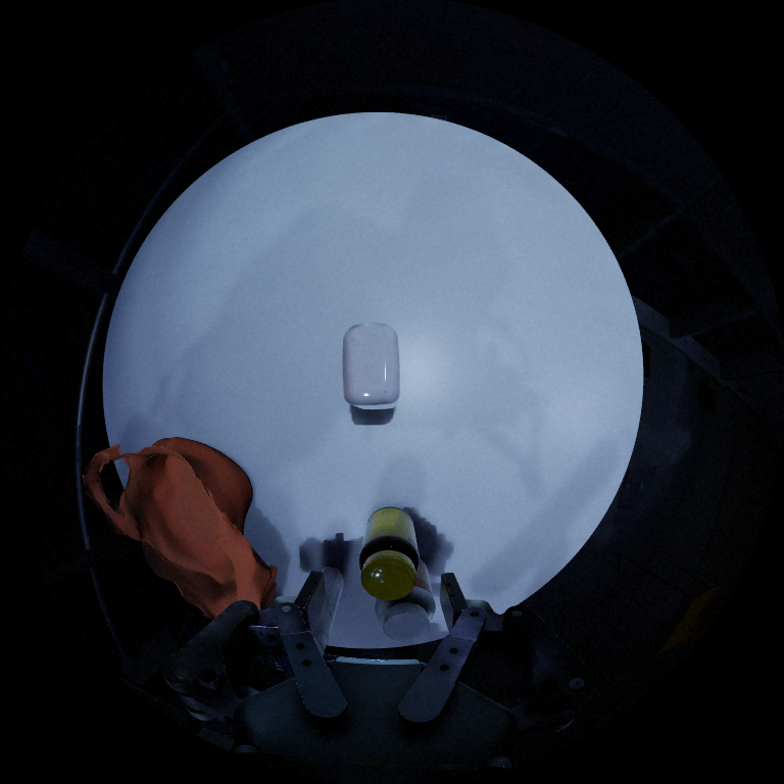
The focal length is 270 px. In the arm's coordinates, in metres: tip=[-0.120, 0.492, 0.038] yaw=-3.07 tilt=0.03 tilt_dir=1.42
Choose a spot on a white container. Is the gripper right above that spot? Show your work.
White container: at (369, 379)
Spot straight below the gripper: (384, 560)
Gap right in the picture ≈ -0.010 m
Gap up in the picture ≈ 0.127 m
Picture right, in the arm's axes = (cos(yaw), sin(yaw)) = (cos(-3.07), sin(-3.07)) = (-0.997, -0.072)
Picture up, in the arm's axes = (-sin(yaw), cos(yaw)) = (0.072, -0.997)
Move = gap right * picture right + gap up * picture up = -0.010 * (-0.997, -0.072) + 0.127 * (0.072, -0.997) = (0.019, -0.126) m
Target = tip + move = (-0.120, 0.492) + (0.019, -0.126) = (-0.101, 0.366) m
Length of the move = sqrt(0.019^2 + (-0.126)^2) = 0.127 m
Lined up (within 0.02 m)? 0.127 >= 0.02, so no
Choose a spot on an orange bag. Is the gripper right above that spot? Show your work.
Orange bag: at (163, 512)
Spot straight below the gripper: (384, 560)
Gap right in the picture ≈ -0.302 m
Gap up in the picture ≈ -0.039 m (measured in the arm's xy plane; from this camera angle, the point appears above the landing spot)
Picture right, in the arm's axes = (cos(yaw), sin(yaw)) = (cos(-3.07), sin(-3.07)) = (-0.997, -0.072)
Picture up, in the arm's axes = (-sin(yaw), cos(yaw)) = (0.072, -0.997)
Move = gap right * picture right + gap up * picture up = -0.302 * (-0.997, -0.072) + (-0.039) * (0.072, -0.997) = (0.298, 0.061) m
Target = tip + move = (-0.120, 0.492) + (0.298, 0.061) = (0.178, 0.553) m
Length of the move = sqrt(0.298^2 + 0.061^2) = 0.304 m
Lined up (within 0.02 m)? 0.304 >= 0.02, so no
